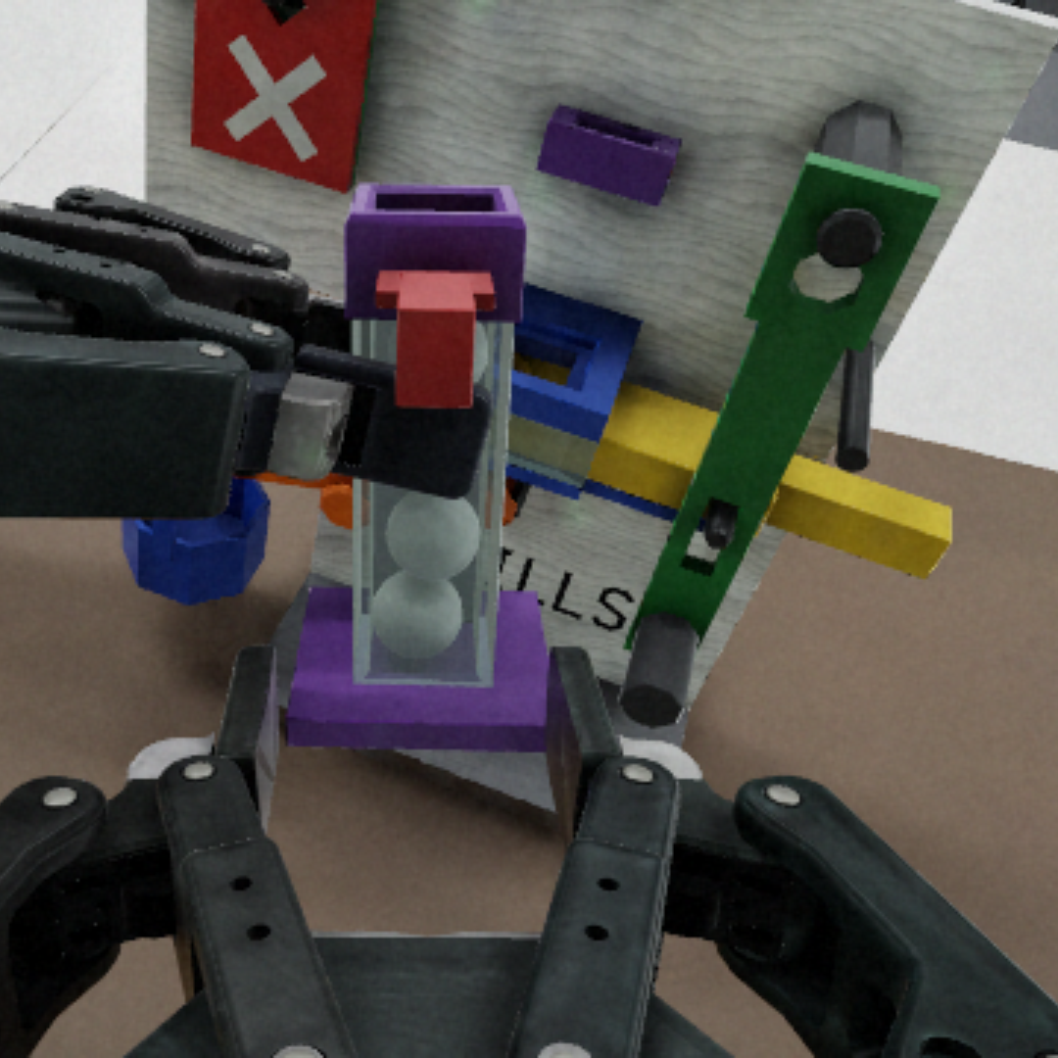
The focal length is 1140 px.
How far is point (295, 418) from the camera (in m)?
0.20
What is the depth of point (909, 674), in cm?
61.7
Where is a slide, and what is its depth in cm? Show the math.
Pixel: (889, 518)
Opposite edges: (848, 552), (872, 482)
Apparent size = sqrt((872 - 848)**2 + (552 - 482)**2) = 74 px
Actual size ~ 2.6 cm
Distance from the camera = focal length * actual size / apparent size = 1140 * 2.6 / 74 = 40.1 cm
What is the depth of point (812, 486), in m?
0.40
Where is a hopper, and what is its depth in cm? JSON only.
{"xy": [439, 304], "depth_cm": 17.7}
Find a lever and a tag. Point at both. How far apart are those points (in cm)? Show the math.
Lever: at (777, 418), depth ~ 36.3 cm
Tag: at (315, 113), depth ~ 40.8 cm
Offset in the image plane ~ 18.7 cm
Depth offset = 40.8 - 36.3 = 4.5 cm
Total distance = sqrt(offset in the image plane**2 + depth offset**2) = sqrt(18.7**2 + 4.5**2) = 19.2 cm
